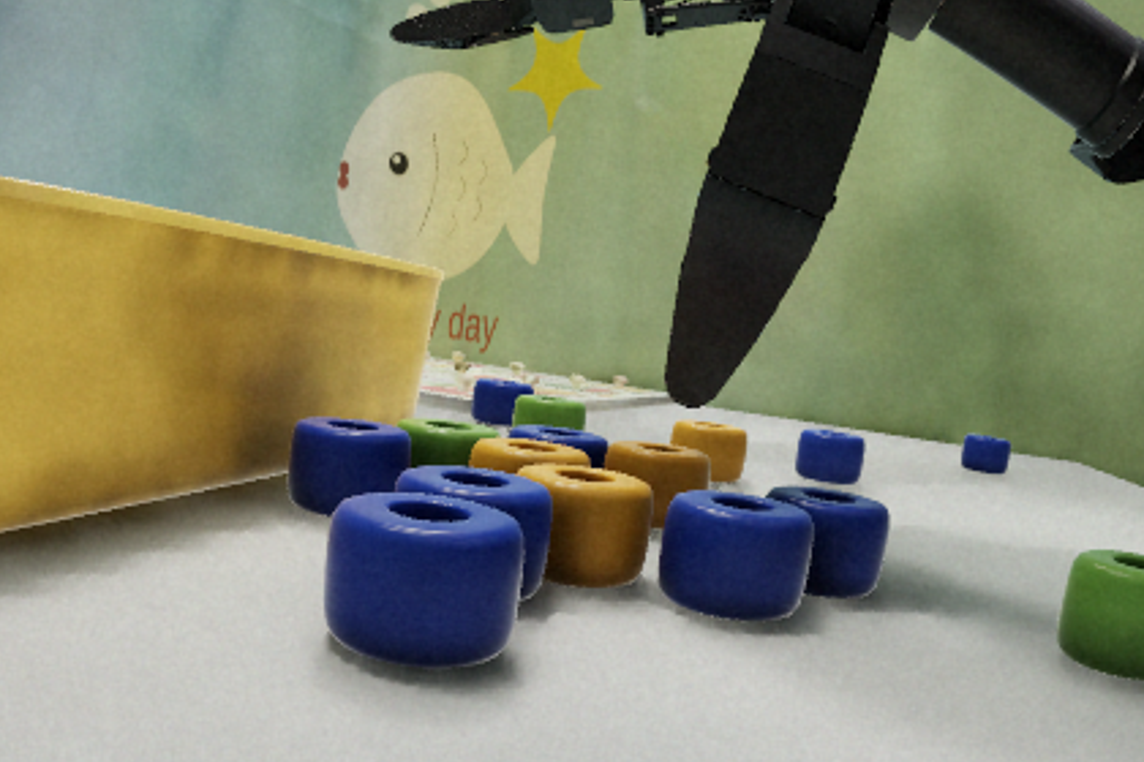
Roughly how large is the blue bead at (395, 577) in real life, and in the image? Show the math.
True size ≈ 2.7 cm
Edges: (324, 569), (519, 591)
Size in pixels = sqrt((519 - 324)^2 + (591 - 569)^2) = 196 px
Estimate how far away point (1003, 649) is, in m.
0.148
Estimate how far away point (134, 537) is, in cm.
15.1
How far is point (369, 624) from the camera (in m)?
0.112
